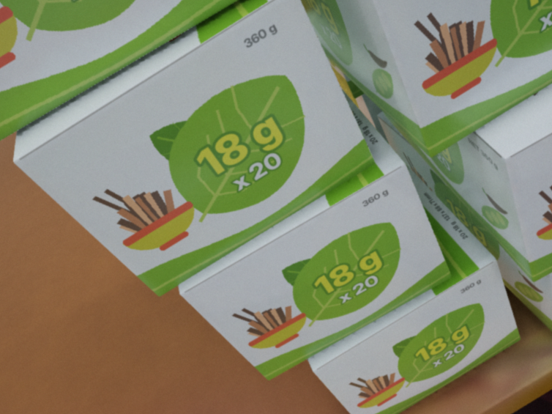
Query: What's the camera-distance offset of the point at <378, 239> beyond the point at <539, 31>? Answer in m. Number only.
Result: 0.040
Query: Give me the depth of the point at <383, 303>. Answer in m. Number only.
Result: 0.230
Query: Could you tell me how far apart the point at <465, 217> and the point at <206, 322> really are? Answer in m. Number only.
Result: 0.188
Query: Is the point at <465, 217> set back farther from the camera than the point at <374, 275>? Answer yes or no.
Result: yes
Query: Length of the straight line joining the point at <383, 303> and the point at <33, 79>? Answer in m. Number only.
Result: 0.156
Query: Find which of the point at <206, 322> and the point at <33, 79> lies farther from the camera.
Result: point at <206, 322>
